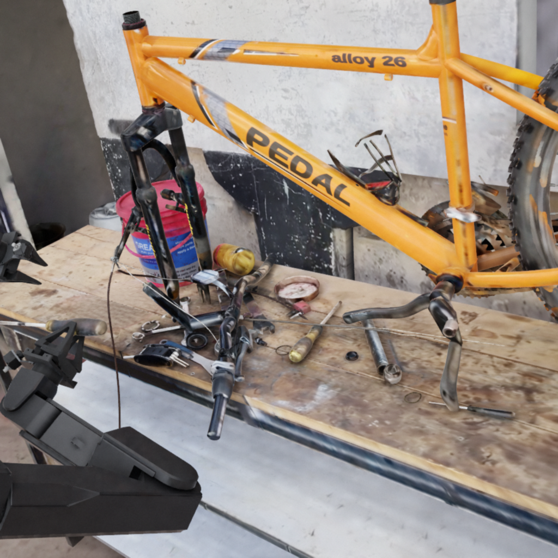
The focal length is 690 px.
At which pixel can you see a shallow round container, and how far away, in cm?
[287,293], 153.5 cm

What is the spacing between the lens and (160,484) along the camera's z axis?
1079 mm

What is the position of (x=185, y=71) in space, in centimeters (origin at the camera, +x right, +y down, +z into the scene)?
(-22.6, -49.9, 167.0)

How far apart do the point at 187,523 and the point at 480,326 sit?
64.6 centimetres

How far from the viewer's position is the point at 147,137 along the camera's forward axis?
1244 mm

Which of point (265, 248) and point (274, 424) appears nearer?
point (274, 424)

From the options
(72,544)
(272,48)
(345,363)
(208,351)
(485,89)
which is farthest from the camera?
(72,544)

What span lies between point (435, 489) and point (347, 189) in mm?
483

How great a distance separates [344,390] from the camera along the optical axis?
1210 millimetres

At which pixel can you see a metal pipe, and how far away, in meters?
[394, 376], 1.190 meters

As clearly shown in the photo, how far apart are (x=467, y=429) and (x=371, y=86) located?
695mm

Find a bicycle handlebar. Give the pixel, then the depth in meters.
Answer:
[222,380], 1.230 meters

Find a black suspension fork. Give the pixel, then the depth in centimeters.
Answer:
(139, 137), 123.5 centimeters

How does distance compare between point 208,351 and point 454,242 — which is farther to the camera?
point 208,351

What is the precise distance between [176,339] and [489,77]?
0.823 m

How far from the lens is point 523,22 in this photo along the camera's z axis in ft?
3.899

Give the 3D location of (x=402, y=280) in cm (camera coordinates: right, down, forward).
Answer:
(28.4, 0.3, 159.8)

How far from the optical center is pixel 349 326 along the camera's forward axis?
1.337 metres

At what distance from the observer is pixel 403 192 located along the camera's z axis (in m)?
1.491

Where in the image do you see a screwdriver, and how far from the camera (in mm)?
(88, 329), 1302 mm

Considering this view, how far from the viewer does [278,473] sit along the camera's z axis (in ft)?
5.197

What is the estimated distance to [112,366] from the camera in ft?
4.884
